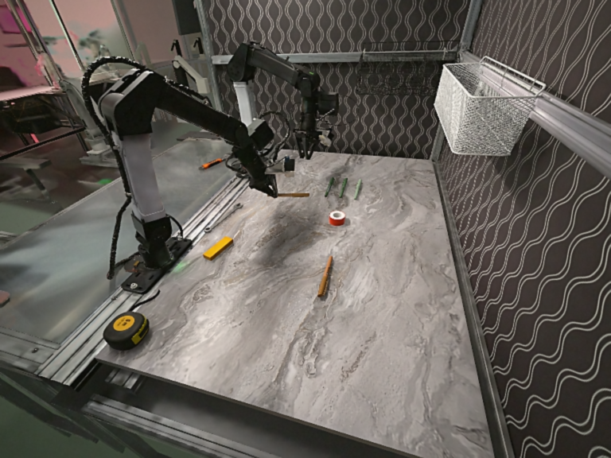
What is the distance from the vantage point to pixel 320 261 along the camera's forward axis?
0.723m

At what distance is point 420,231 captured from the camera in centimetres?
81.2

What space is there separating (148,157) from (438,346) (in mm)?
701

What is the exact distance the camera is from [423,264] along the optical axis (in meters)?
0.705

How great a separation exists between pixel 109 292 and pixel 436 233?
875 millimetres

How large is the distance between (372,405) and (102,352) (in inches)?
20.41

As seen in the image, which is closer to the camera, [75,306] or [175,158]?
[75,306]

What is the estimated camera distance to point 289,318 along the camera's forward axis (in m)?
0.589

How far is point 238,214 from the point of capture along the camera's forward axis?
918 mm

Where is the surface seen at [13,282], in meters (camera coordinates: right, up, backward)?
(-0.735, -0.135, -0.694)

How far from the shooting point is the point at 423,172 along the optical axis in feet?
3.675

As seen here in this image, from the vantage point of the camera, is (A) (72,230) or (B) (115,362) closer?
(B) (115,362)

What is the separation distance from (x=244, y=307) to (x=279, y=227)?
11.94 inches

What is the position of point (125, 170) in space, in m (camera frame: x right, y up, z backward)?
(-0.379, 0.123, -0.580)

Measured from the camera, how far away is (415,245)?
764 millimetres

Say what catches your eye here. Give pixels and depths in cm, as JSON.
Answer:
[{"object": "black wire basket", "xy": [364, 92], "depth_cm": 106.7}, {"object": "yellow block", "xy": [223, 242], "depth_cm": 77.7}, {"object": "mesh basket", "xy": [449, 121], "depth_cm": 57.7}]

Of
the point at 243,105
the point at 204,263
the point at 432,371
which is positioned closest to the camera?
the point at 432,371

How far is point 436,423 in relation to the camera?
16.90 inches
